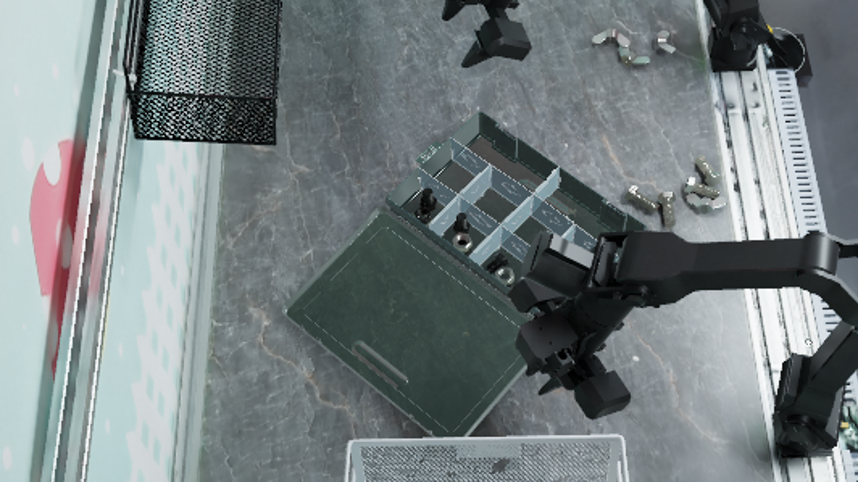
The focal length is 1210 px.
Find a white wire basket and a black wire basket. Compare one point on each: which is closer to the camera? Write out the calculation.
White wire basket: pixel (510, 450), depth ≈ 109.7 cm
Black wire basket: pixel (134, 95), depth ≈ 123.2 cm
Comparison: 109.7 < 123.2
Closer to the camera: white wire basket
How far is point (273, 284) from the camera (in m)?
1.603
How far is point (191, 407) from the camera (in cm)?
155.7
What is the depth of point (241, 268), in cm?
161.3
